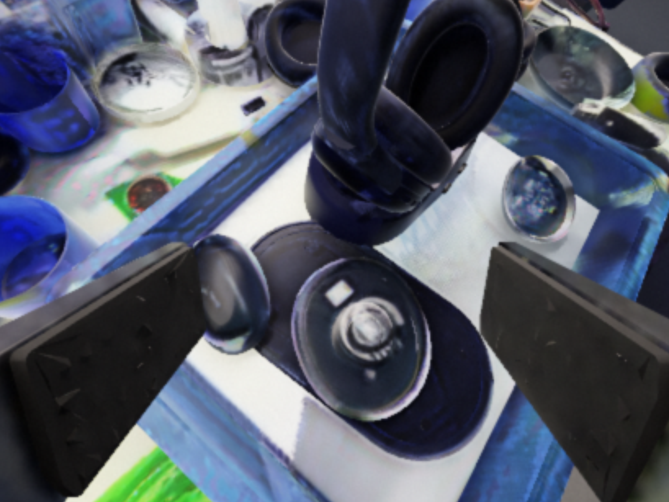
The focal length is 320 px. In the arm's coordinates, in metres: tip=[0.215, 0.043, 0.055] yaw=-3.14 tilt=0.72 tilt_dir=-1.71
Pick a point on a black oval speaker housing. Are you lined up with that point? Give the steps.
Black oval speaker housing: pixel (363, 311)
Going straight down, the gripper lands at: (319, 345)
Gap right in the picture ~ 0.026 m
Gap up in the picture ~ 0.019 m
Picture right, in the arm's axes = (cos(yaw), sin(yaw)) = (cos(-3.14), sin(-3.14)) = (-1.000, -0.002)
Picture up, in the arm's axes = (-sin(yaw), cos(yaw)) = (0.002, -1.000)
Move = gap right * picture right + gap up * picture up = 0.026 * (-1.000, -0.002) + 0.019 * (0.002, -1.000) = (-0.026, -0.019) m
New position = tip + move = (0.215, 0.043) + (-0.026, -0.019) = (0.189, 0.024) m
Distance to move = sqrt((-0.026)**2 + (-0.019)**2) = 0.032 m
Lined up (within 0.02 m)? 0.032 >= 0.02, so no
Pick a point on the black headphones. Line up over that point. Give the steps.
Black headphones: pixel (440, 113)
Going straight down, the gripper lands at: (319, 345)
Gap right in the picture ~ 0.079 m
Gap up in the picture ~ 0.155 m
Picture right, in the arm's axes = (cos(yaw), sin(yaw)) = (cos(-3.14), sin(-3.14)) = (-1.000, -0.002)
Picture up, in the arm's axes = (-sin(yaw), cos(yaw)) = (0.002, -1.000)
Move = gap right * picture right + gap up * picture up = 0.079 * (-1.000, -0.002) + 0.155 * (0.002, -1.000) = (-0.079, -0.155) m
New position = tip + move = (0.215, 0.043) + (-0.079, -0.155) = (0.136, -0.112) m
Distance to move = sqrt((-0.079)**2 + (-0.155)**2) = 0.174 m
Already lined up (within 0.02 m)? 0.174 >= 0.02, so no
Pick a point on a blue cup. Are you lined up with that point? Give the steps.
Blue cup: pixel (69, 126)
Going straight down, the gripper lands at: (319, 345)
Gap right in the picture ~ -0.193 m
Gap up in the picture ~ 0.155 m
Picture right, in the arm's axes = (cos(yaw), sin(yaw)) = (cos(-3.14), sin(-3.14)) = (-1.000, -0.002)
Picture up, in the arm's axes = (-sin(yaw), cos(yaw)) = (0.002, -1.000)
Move = gap right * picture right + gap up * picture up = -0.193 * (-1.000, -0.002) + 0.155 * (0.002, -1.000) = (0.193, -0.155) m
New position = tip + move = (0.215, 0.043) + (0.193, -0.155) = (0.408, -0.112) m
Distance to move = sqrt(0.193**2 + (-0.155)**2) = 0.248 m
Lined up (within 0.02 m)? 0.248 >= 0.02, so no
